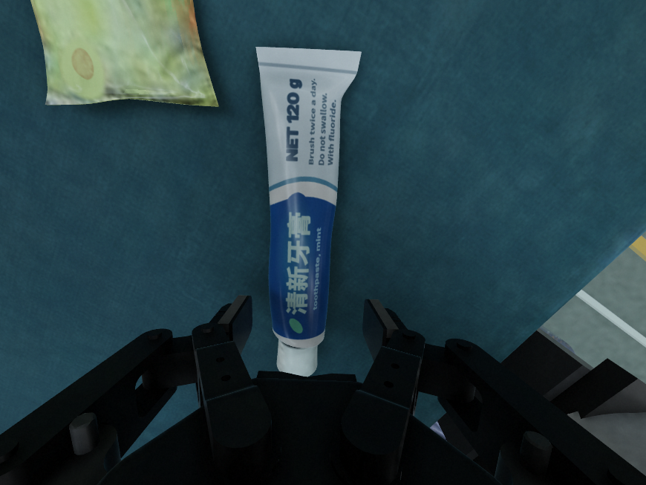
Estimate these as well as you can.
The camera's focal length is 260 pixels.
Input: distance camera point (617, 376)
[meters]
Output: 0.198
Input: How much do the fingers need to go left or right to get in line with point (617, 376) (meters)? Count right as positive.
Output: 0.233
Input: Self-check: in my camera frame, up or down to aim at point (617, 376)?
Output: down
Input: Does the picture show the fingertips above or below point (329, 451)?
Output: above
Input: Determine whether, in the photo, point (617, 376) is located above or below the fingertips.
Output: below
